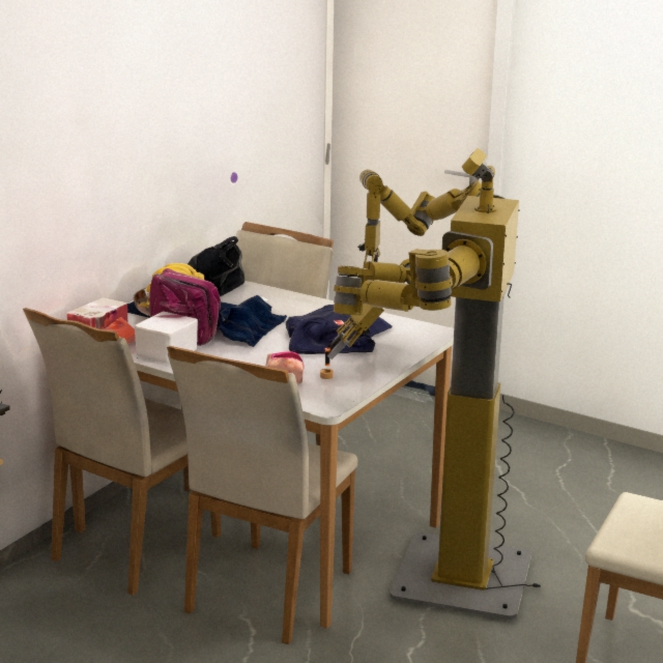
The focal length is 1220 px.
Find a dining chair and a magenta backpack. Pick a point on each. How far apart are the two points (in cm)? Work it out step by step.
Dining chair: at (235, 454), depth ≈ 389.8 cm
Magenta backpack: at (186, 291), depth ≈ 419.9 cm
Difference across the image ≈ 56.4 cm
Depth difference = 419.9 - 389.8 = 30.1 cm
Straight-line distance = sqrt(difference across the image^2 + depth difference^2) = sqrt(56.4^2 + 30.1^2) = 63.9 cm
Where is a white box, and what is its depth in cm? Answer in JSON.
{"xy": [174, 324], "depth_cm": 413.0}
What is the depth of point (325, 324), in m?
4.32
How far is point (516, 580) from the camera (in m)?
4.32
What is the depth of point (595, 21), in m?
4.89
